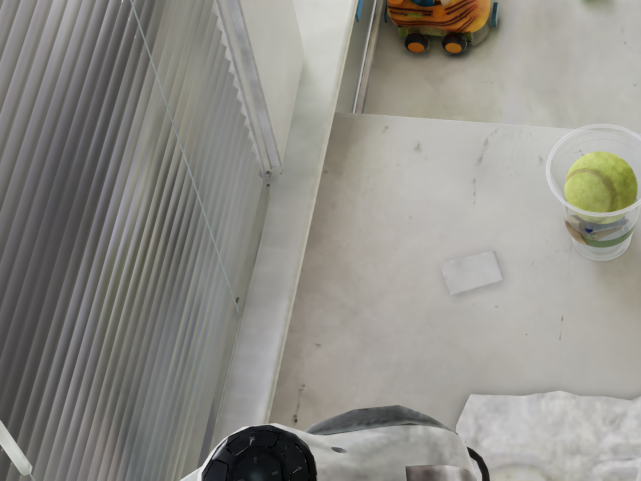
Judging by eye, the small white block @ (465, 276) is 5.1 feet from the camera.
In camera coordinates, the point at (555, 466) has a depth of 4.8 feet.
Measured from the camera, the point at (482, 69) is 6.4 feet away.
